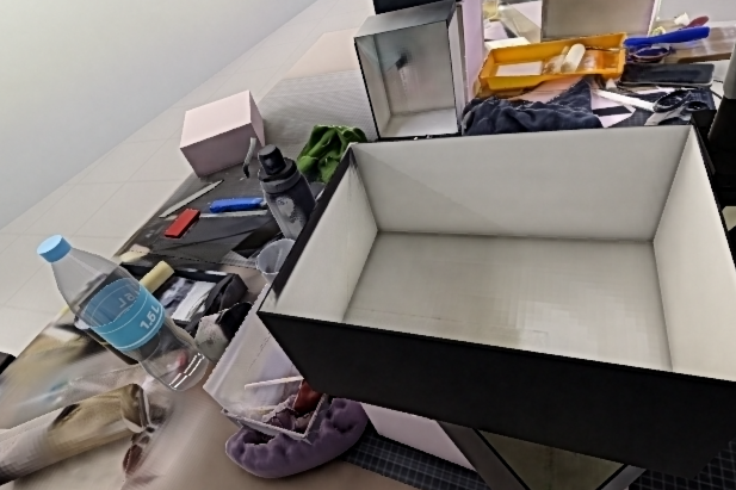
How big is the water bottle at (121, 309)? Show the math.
Actual size: about 30.7 cm
Endpoints: (42, 242), (201, 378)
Size in the image = sqrt((201 - 42)^2 + (378 - 242)^2) = 209 px
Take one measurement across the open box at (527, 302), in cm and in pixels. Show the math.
Actual size: about 23.1 cm
Endpoints: (497, 433), (568, 130)
Size in the image = sqrt((568 - 497)^2 + (433 - 130)^2) = 311 px
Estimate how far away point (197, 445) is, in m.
0.610
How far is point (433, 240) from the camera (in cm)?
43.6
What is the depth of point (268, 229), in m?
0.896
